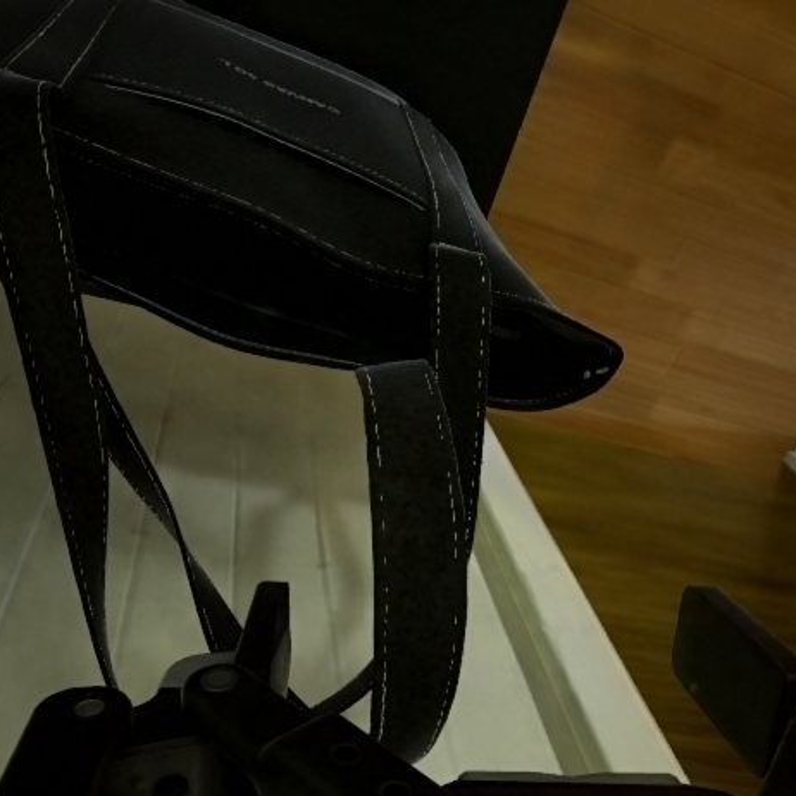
(1) I'm trying to aim at the black bag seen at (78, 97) — tell me the sideways and up/down shift. Report lengths in centimeters.
Solution: left 16.6 centimeters; up 15.8 centimeters
(2) Which is in closer range of the fingertips, point (466, 695) or point (155, 138)?
Solution: point (155, 138)
(3) State the distance between the gripper fingertips and point (92, 503). Report lengths in centimeters.
Solution: ~20.0 centimeters
